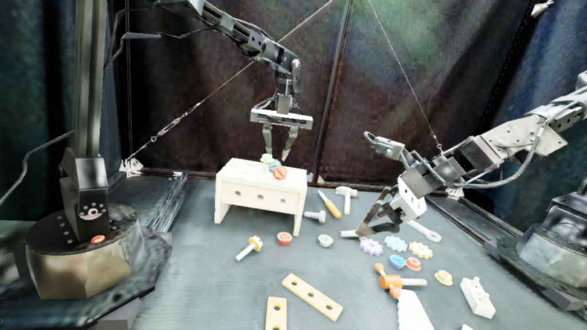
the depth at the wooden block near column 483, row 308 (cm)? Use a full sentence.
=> Relative to the camera, the wooden block near column 483, row 308 sits at a depth of 44.3 cm.
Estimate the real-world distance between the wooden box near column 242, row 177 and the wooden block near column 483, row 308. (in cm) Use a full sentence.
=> The wooden box near column 242, row 177 and the wooden block near column 483, row 308 sit about 52.8 cm from each other.
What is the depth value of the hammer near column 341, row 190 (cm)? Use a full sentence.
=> The hammer near column 341, row 190 lies at roughly 84.6 cm from the camera.
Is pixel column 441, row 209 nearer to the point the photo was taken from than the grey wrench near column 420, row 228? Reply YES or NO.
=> NO
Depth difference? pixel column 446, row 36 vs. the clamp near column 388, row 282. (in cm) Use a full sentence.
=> Seen from the camera, pixel column 446, row 36 lies further off than the clamp near column 388, row 282 by about 31.8 cm.
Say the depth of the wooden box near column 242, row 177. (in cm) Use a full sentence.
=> The wooden box near column 242, row 177 has a depth from the camera of 55.1 cm.
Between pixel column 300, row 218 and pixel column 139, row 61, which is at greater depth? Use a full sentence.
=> From the camera's viewpoint, the farther of pixel column 300, row 218 and pixel column 139, row 61 is pixel column 139, row 61.
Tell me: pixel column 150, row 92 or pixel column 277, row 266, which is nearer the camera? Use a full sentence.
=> Of pixel column 150, row 92 and pixel column 277, row 266, the shallower in depth is pixel column 277, row 266.
